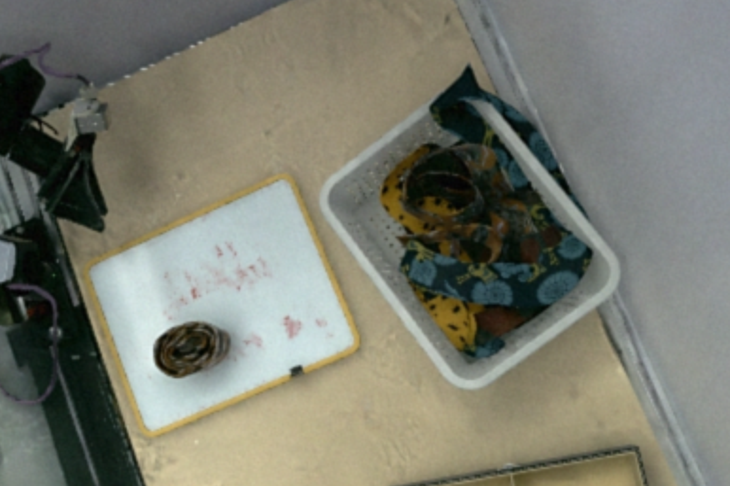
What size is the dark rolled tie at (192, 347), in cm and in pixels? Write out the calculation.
Actual size ~ 11.5 cm
Edge pixels: (153, 360), (230, 335)
Apparent size = sqrt((230 - 153)**2 + (360 - 335)**2) = 81 px
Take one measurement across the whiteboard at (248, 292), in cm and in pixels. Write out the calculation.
Actual size ~ 35.7 cm
Edge pixels: (111, 350), (327, 259)
Apparent size = sqrt((327 - 111)**2 + (350 - 259)**2) = 234 px
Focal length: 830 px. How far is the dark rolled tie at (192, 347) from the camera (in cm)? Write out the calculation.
Distance = focal length * actual size / apparent size = 830 * 11.5 / 81 = 117.8 cm
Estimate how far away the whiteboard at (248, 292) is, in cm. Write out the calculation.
Distance = focal length * actual size / apparent size = 830 * 35.7 / 234 = 126.6 cm
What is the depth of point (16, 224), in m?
1.317
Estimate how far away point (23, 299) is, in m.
1.289
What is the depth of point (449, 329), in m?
1.117
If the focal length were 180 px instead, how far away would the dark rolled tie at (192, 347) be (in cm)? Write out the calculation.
Distance = focal length * actual size / apparent size = 180 * 11.5 / 81 = 25.6 cm
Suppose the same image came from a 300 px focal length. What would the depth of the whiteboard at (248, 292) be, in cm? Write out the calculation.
Distance = focal length * actual size / apparent size = 300 * 35.7 / 234 = 45.8 cm
